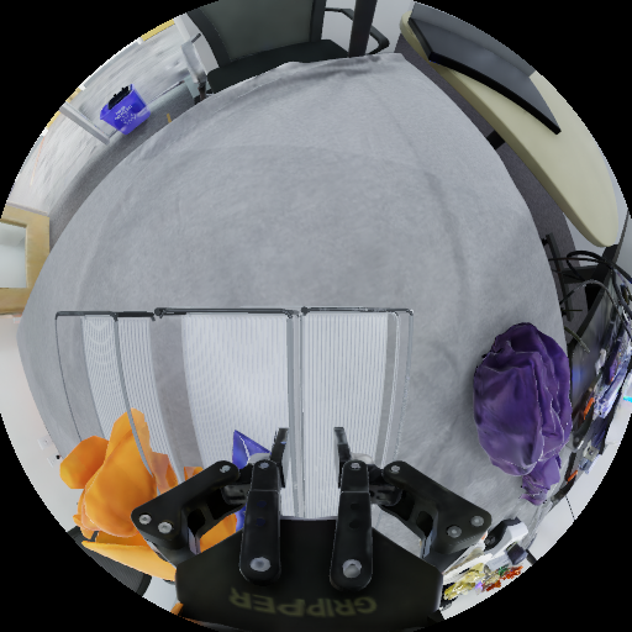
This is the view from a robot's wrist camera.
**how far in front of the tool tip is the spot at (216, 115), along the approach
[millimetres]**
35 millimetres in the pointing direction.

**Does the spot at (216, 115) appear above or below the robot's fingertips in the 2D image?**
In the 2D image, the spot at (216, 115) is above the robot's fingertips.

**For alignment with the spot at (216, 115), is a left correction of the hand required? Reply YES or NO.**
YES

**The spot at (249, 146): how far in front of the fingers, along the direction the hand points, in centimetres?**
Around 4.0 centimetres to go.

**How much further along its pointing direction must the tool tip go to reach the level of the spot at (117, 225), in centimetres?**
The spot at (117, 225) is 4.0 centimetres ahead.

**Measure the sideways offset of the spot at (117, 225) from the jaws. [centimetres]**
21.5 centimetres left, more or less.

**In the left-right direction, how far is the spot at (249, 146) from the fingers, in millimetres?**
Probably 60 millimetres left.

